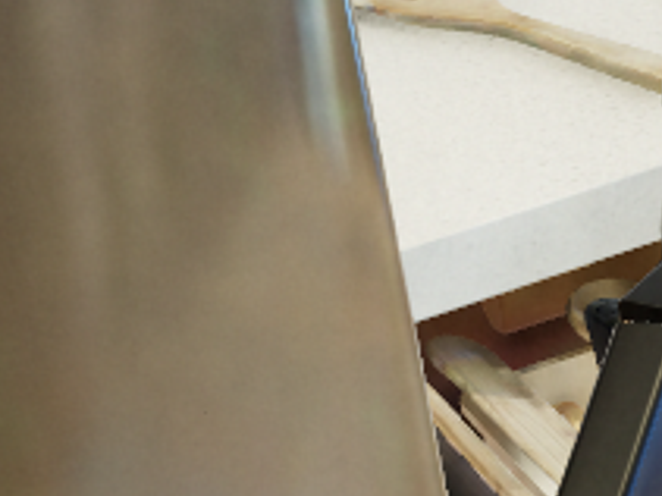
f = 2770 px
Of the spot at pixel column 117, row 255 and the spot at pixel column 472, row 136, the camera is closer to the spot at pixel column 117, row 255.
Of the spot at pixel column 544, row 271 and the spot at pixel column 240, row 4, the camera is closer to the spot at pixel column 240, row 4.
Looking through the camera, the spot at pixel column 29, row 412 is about 0.987m away.
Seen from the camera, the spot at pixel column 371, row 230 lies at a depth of 1.031m.
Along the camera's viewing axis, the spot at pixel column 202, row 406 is 1.019m out.
